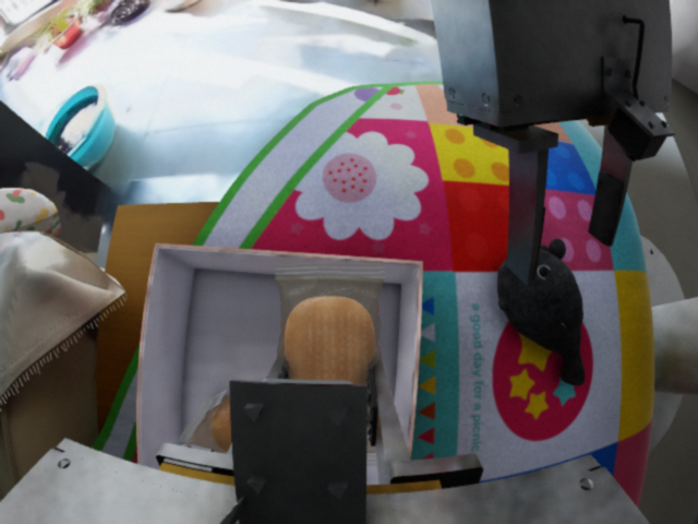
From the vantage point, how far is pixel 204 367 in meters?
0.245

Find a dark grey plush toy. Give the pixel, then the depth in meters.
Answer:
(540, 301), 0.212 meters

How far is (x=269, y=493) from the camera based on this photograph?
53 millimetres

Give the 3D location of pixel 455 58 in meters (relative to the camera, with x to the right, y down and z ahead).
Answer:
(0.046, -0.089, 0.118)

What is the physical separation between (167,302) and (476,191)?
0.938 feet

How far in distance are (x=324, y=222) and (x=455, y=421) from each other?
8.06 inches

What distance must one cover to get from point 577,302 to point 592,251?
0.361ft

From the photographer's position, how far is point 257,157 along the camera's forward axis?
301 mm

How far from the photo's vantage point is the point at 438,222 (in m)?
0.280

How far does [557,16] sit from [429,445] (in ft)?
0.964

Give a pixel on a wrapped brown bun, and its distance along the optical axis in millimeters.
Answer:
[347, 330], 150 millimeters

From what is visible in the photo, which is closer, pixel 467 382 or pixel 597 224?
pixel 597 224

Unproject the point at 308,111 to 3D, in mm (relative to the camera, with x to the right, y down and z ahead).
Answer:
(-46, -168, 337)

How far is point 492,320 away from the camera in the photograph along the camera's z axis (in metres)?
0.259

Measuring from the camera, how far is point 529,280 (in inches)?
6.98

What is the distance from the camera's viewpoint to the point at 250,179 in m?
0.291

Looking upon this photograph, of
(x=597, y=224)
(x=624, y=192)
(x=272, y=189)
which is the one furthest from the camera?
(x=272, y=189)

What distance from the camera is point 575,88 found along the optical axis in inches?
4.17

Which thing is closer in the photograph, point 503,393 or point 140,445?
point 140,445
